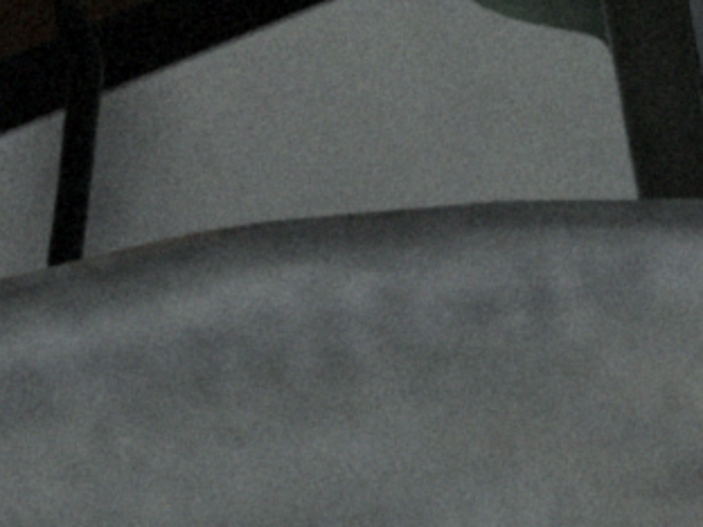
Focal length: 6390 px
From the lens, the black keyboard cable at (x=82, y=147) is about 26.5 inches away.
The spot at (x=242, y=242) appears at a camera distance of 12.1 inches.
The real-world distance between the black keyboard cable at (x=82, y=147) and the spot at (x=118, y=70) is approximately 1.7 inches.
The camera's distance to the spot at (x=203, y=181) comes out to 26.8 inches.
A string stretched from the spot at (x=433, y=487) to the spot at (x=125, y=131) would measure 14.9 inches.
The spot at (x=125, y=131) has a depth from the camera of 27.0 inches.
